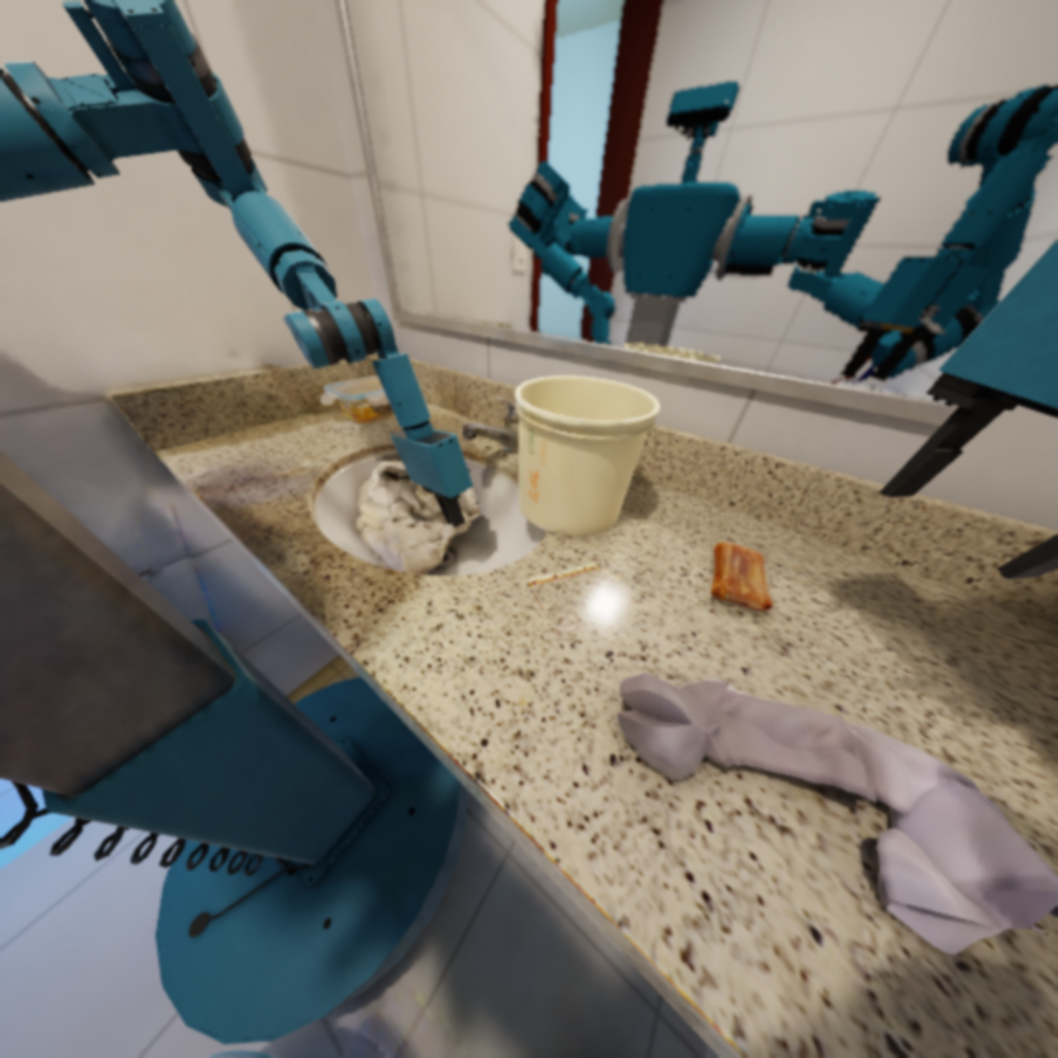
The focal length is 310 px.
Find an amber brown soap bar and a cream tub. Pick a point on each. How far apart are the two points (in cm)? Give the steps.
Amber brown soap bar: pixel (748, 571), depth ≈ 40.0 cm
Cream tub: pixel (562, 481), depth ≈ 41.6 cm
Gap in the image plane ≈ 26.2 cm
Depth gap = 41.6 - 40.0 = 1.6 cm
Distance = sqrt(gap in the image plane^2 + depth gap^2) = sqrt(26.2^2 + 1.6^2) = 26.2 cm
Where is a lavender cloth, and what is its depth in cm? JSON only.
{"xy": [974, 848], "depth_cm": 19.6}
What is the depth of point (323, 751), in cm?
49.7
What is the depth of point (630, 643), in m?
0.34
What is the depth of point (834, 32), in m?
0.30
